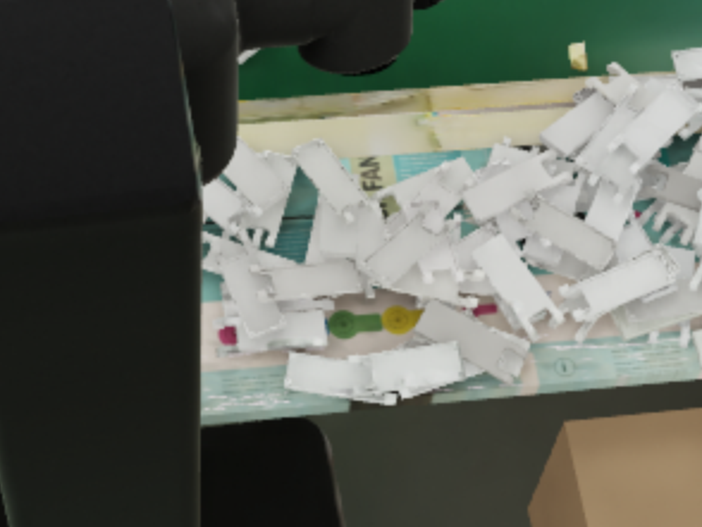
Say how far pixel (653, 454) is from the cover at pixel (256, 315). Roughly is fine. Don't use digits.
Answer:
Forty-two centimetres.
How far is the cover at pixel (256, 315) from me, looking through this camera? Roughly is fine. Don't use digits.
Answer:
One hundred seventy-nine centimetres.
Estimate how far from the lens pixel (311, 87) is. Roughly is fine. Don't use digits.
Answer:
One hundred ninety-eight centimetres.
depth check: pixel (63, 58) vs pixel (223, 232), which is farther
Answer:
Pixel (223, 232).
What is the direct line distance between pixel (63, 58) and pixel (25, 456)? Roughly is fine. Don't use digits.
Answer:
Thirty-four centimetres.
How far does the camera sit from pixel (103, 249)? Roughly is fine. Don't use digits.
Answer:
One hundred nine centimetres.
